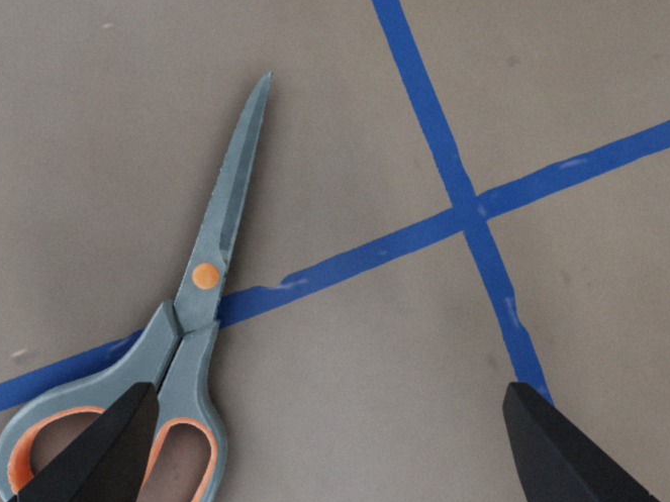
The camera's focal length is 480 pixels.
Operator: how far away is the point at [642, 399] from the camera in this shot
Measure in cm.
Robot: From where the picture was taken, the point at [642, 399] is about 20 centimeters away.
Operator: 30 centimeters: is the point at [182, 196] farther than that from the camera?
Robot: no
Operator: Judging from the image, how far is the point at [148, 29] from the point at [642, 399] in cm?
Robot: Measured point to point, the point at [148, 29] and the point at [642, 399] are 25 centimeters apart.
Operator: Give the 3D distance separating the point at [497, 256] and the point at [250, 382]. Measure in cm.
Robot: Between the point at [497, 256] and the point at [250, 382], the distance is 11 centimeters.
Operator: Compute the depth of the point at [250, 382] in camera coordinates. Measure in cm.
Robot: The point at [250, 382] is at a depth of 19 centimeters.
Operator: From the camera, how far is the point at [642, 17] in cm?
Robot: The depth at the point at [642, 17] is 19 centimeters.
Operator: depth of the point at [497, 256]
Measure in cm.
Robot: The distance between the lens and the point at [497, 256] is 19 centimeters.
